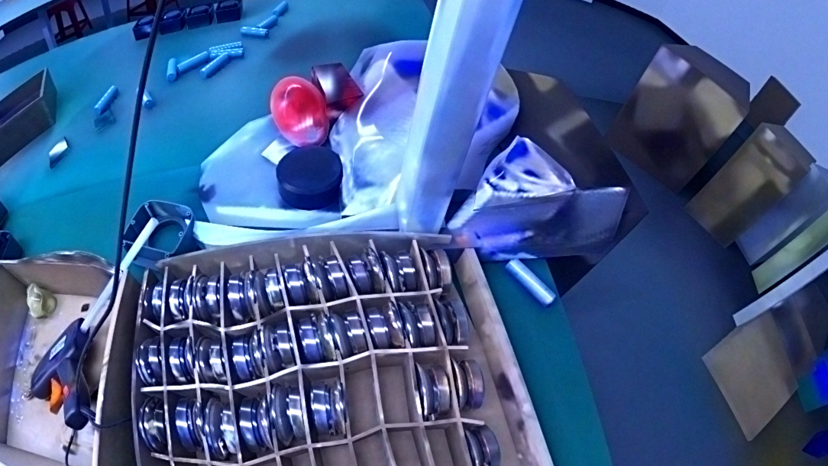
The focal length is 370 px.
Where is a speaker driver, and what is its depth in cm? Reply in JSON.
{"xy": [467, 392], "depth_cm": 29.1}
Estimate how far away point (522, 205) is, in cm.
42.3
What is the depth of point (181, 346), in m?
0.251
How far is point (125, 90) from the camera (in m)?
0.451
